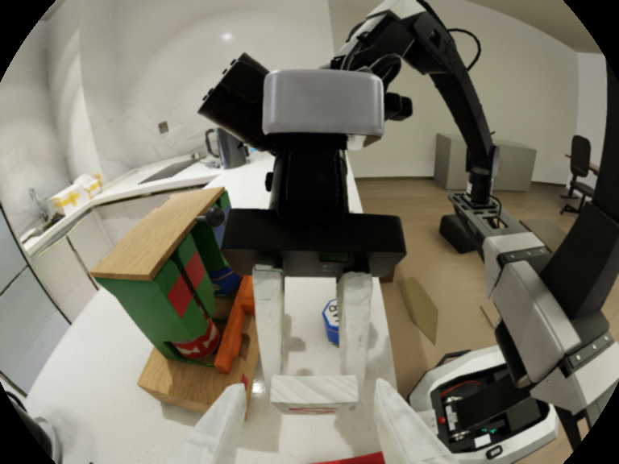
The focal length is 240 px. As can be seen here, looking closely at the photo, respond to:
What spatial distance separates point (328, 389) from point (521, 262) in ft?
1.340

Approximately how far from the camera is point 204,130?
5.105ft

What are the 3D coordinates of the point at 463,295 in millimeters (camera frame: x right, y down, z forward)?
(1010, 414, 1285)

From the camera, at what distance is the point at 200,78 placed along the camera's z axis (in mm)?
1341

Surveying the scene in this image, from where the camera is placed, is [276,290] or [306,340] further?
[306,340]

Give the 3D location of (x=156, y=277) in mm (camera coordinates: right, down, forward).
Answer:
(-110, 33, 144)

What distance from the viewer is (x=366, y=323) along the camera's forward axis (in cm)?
12.1

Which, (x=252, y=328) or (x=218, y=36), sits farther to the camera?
(x=218, y=36)

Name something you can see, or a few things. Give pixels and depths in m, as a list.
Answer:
- orange wooden bar (240, 311): 0.258 m

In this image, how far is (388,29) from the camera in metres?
0.171

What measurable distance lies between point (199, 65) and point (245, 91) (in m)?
1.785

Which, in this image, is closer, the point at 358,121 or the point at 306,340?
the point at 358,121

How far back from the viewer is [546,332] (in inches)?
7.05

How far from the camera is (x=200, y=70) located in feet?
4.289

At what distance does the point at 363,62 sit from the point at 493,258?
15.16 inches

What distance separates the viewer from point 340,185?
138mm

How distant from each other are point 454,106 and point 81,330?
81.2 centimetres

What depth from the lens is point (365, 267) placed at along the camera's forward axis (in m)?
0.134
